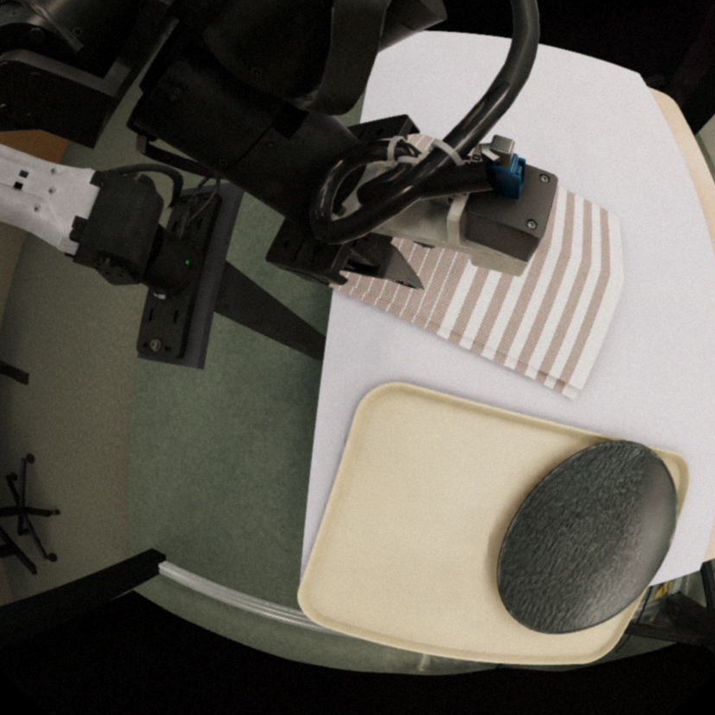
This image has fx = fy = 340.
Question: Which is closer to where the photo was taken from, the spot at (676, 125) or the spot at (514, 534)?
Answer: The spot at (514, 534).

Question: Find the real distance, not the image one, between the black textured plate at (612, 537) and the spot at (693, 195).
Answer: 46.1 centimeters.

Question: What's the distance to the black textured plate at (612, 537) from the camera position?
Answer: 23.8 centimeters.

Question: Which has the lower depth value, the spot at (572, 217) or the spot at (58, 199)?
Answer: The spot at (58, 199).

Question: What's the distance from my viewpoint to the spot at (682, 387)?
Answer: 25.0 centimeters.

